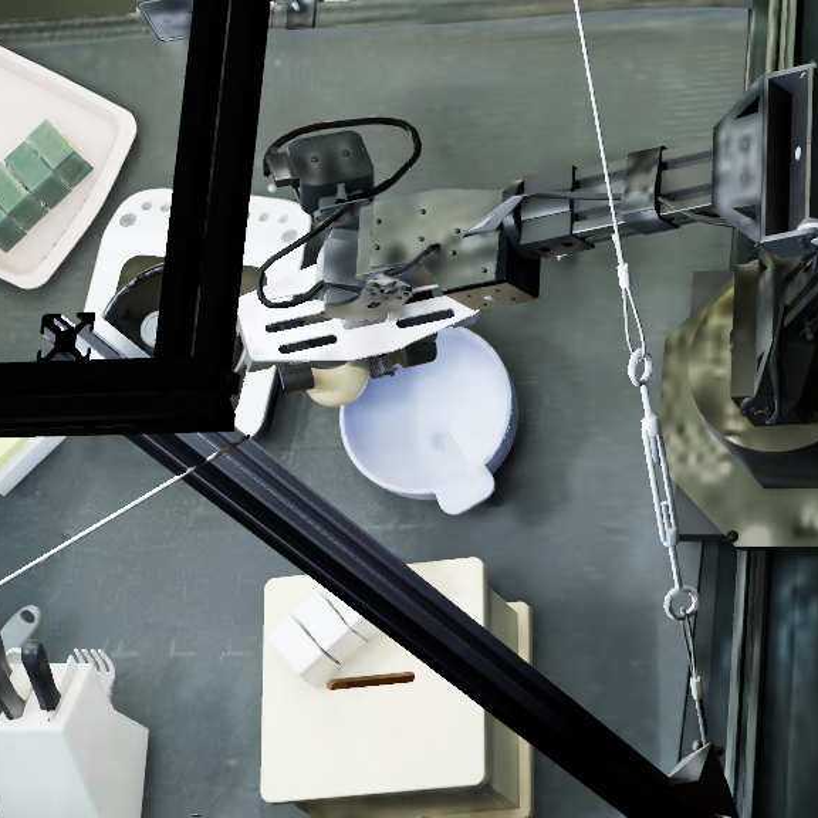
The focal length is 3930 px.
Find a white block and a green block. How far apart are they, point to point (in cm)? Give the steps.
White block: pixel (321, 619), depth ≈ 249.3 cm
Green block: pixel (29, 156), depth ≈ 280.5 cm
Offset in the image plane ≈ 38.6 cm
Depth offset = 280.5 - 249.3 = 31.2 cm
Total distance = √(offset in the image plane² + depth offset²) = √(38.6² + 31.2²) = 49.6 cm
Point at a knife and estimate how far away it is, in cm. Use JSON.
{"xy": [51, 695], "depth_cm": 253.4}
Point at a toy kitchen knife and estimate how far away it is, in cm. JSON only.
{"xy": [3, 692], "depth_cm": 253.8}
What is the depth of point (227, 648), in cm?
267.4
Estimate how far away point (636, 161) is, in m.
2.227
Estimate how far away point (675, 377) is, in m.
2.601
